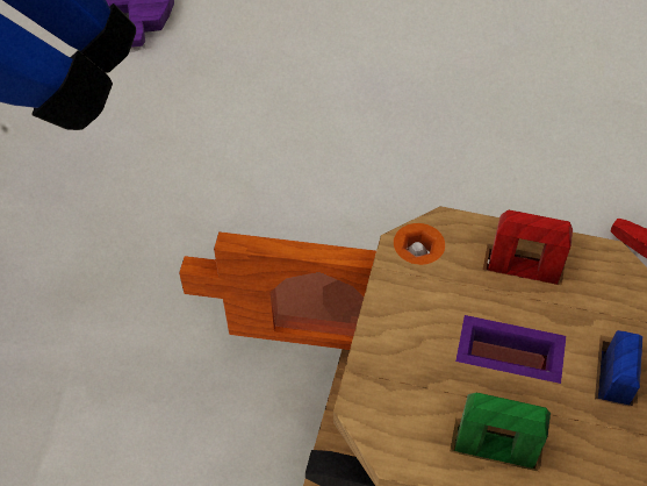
Checking the green wall at pixel x=525, y=424 against the red wall at pixel x=560, y=249, the farther from the camera turns out to be the red wall.
Checking pixel x=99, y=423 against pixel x=351, y=156, the farther from the camera turns out to be pixel x=351, y=156.
Checking pixel x=366, y=430 against the door at pixel x=323, y=305, the farther from the camera turns out to be the door at pixel x=323, y=305.
